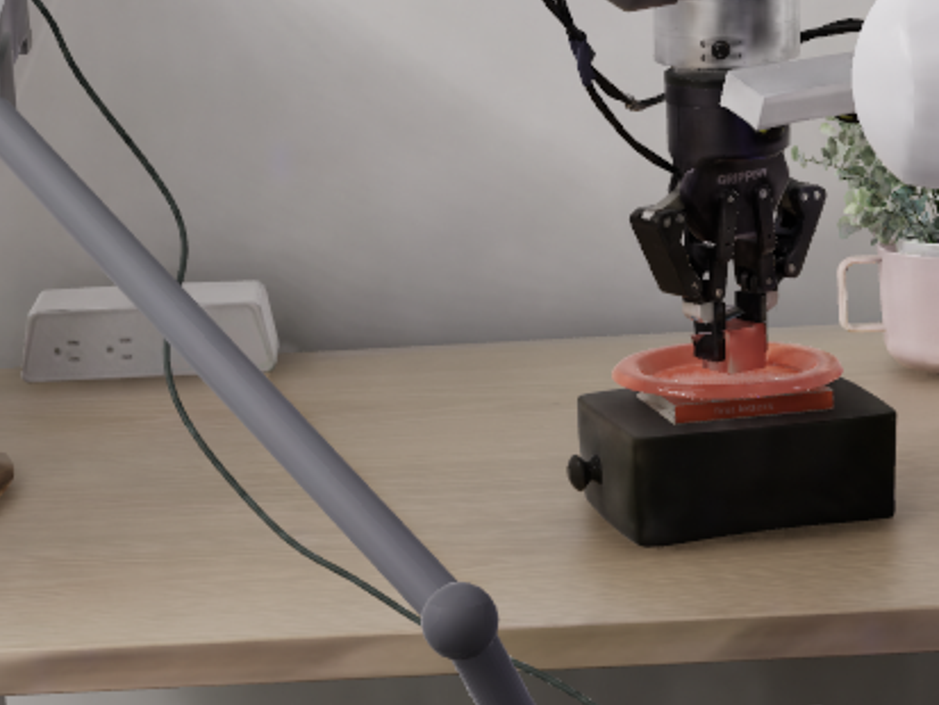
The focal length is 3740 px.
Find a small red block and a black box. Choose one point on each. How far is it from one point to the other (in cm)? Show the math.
Small red block: at (740, 360), depth ≈ 227.9 cm
Black box: at (810, 453), depth ≈ 225.2 cm
Gap in the image plane ≈ 6.9 cm
Depth gap = 227.9 - 225.2 = 2.7 cm
Distance = sqrt(gap in the image plane^2 + depth gap^2) = sqrt(6.9^2 + 2.7^2) = 7.4 cm
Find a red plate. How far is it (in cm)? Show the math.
Pixel: (644, 374)
Edges: (612, 374), (843, 368)
Size in the image = sqrt((843 - 612)^2 + (374 - 368)^2) = 231 px
True size ≈ 14.0 cm
Depth = focal length * true size / size in the image = 3740 * 14.0 / 231 = 226.7 cm
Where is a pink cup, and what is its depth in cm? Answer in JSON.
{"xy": [912, 339], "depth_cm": 262.5}
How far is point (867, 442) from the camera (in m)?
2.258
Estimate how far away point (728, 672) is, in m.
2.919
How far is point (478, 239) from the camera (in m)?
2.838
